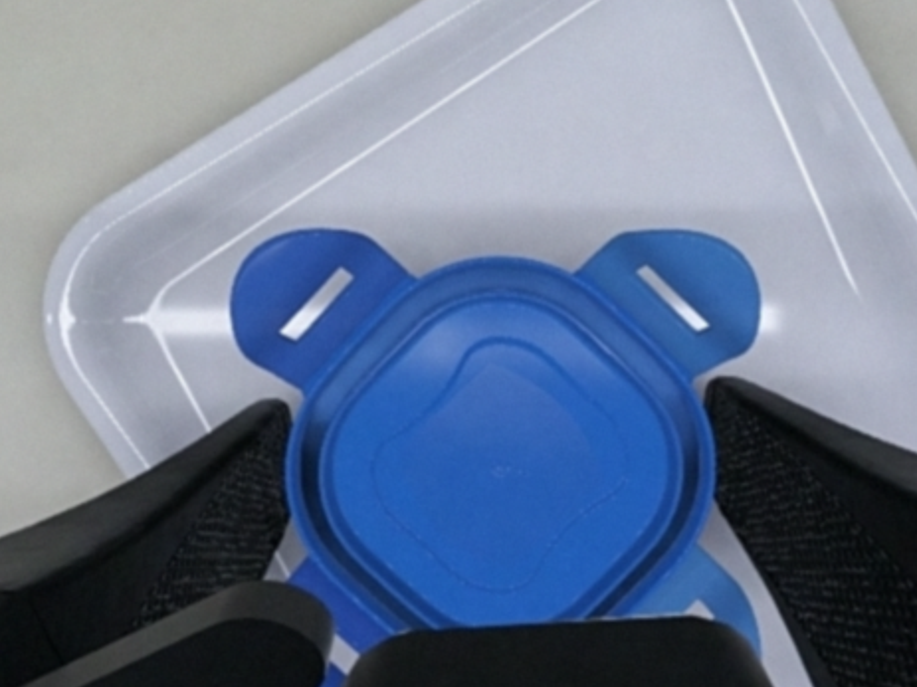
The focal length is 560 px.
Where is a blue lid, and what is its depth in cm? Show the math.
Position in the image: (539, 490)
Opposite edges: (287, 444), (714, 446)
Apparent size = √((714 - 287)² + (446 - 444)²) = 427 px
Actual size ≈ 8.9 cm
Depth = focal length × actual size / apparent size = 560 × 8.9 / 427 = 11.7 cm
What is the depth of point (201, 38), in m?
0.135
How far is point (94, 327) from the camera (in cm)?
13.2
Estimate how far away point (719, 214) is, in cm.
13.7
